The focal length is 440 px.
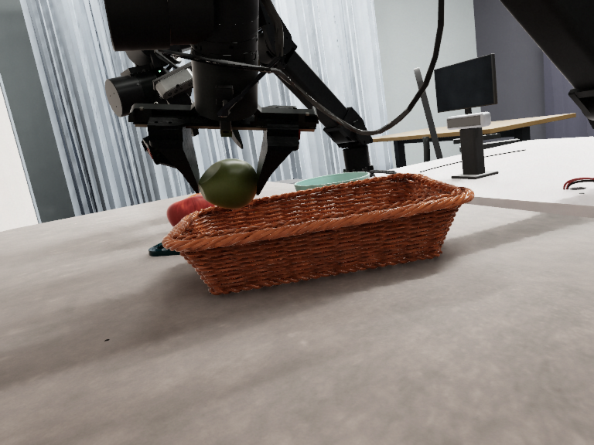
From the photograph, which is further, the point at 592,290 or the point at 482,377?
the point at 592,290

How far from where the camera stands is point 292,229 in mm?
383

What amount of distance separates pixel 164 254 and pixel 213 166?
0.734 ft

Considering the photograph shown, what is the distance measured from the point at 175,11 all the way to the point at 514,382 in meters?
0.317

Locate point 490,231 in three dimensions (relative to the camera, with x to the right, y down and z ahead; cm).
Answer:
(21.8, 1.0, 50.0)

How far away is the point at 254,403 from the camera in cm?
24.5

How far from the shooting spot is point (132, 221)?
1.019m

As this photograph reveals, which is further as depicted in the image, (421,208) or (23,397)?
(421,208)

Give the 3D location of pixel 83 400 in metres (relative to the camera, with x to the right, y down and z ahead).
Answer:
(-0.133, 0.111, 0.276)

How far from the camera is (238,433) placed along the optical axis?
8.74 inches

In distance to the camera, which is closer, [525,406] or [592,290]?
[525,406]

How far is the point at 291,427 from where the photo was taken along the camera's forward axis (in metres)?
0.220

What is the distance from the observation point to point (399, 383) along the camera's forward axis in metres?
0.243

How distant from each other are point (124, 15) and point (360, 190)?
346 mm

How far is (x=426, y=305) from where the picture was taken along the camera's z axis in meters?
0.335

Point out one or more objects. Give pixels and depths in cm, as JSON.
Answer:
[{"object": "brown wicker basket", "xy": [376, 238], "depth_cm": 41.1}, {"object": "green fruit", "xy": [233, 186], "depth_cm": 43.1}]

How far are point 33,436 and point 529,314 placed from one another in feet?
1.018

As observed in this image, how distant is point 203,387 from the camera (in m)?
0.270
